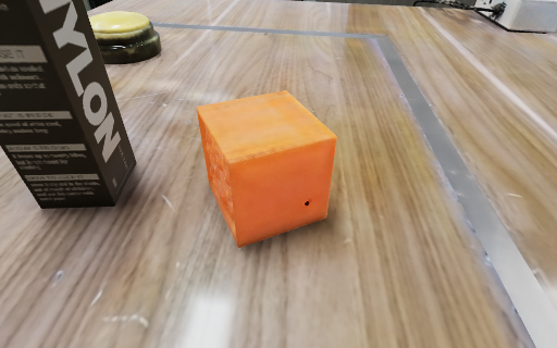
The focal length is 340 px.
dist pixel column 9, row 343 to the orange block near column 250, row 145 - 4.9 in.
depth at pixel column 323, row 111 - 11.5 in.
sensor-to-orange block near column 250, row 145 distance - 5.8 in.
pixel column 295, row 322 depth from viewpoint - 5.6 in.
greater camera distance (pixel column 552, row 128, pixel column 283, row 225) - Pixel column 552, row 128.
